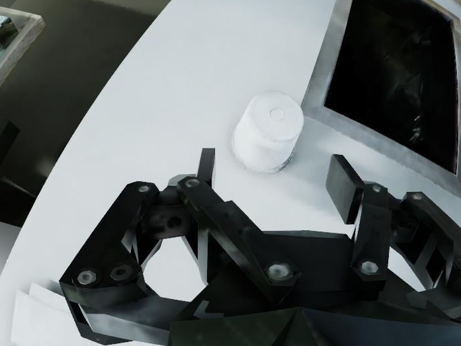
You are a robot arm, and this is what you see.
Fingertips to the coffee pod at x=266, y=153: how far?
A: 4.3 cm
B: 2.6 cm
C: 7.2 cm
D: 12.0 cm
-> B
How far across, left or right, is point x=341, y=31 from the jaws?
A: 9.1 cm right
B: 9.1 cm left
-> A
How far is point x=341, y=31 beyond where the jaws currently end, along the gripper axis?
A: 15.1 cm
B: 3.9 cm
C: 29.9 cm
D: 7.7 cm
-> A
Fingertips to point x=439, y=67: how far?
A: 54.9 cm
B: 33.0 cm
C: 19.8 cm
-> B
